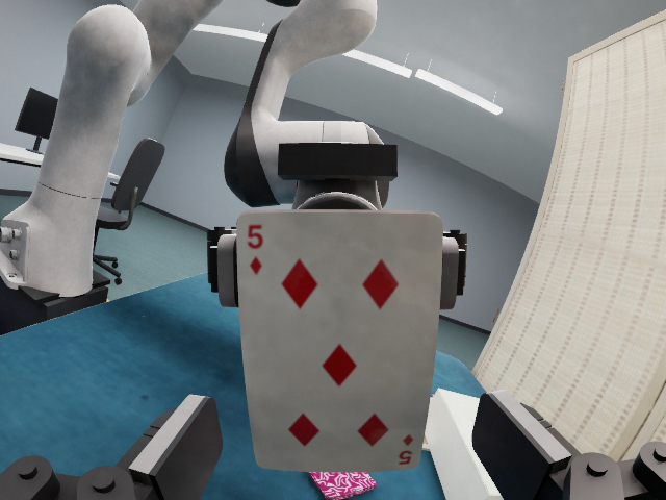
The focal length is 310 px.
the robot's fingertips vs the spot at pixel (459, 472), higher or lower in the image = higher
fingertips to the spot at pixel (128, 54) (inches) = 15.8
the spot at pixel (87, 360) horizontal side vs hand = left
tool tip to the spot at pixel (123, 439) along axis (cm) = 8.8
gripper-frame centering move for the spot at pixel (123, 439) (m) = 0.174 left, then 0.108 down
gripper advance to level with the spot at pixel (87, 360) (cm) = 15.2
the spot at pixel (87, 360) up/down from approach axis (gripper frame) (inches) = 3.0 down
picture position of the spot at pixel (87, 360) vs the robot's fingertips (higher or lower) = higher
